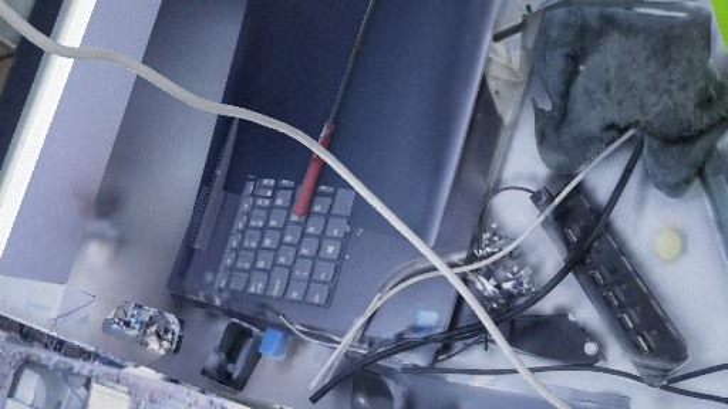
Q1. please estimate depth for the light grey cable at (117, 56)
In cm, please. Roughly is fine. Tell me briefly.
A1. Roughly 54 cm.

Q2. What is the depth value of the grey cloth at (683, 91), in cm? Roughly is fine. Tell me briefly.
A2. Depth: 84 cm.

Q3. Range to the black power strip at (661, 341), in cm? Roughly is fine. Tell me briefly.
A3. About 80 cm.

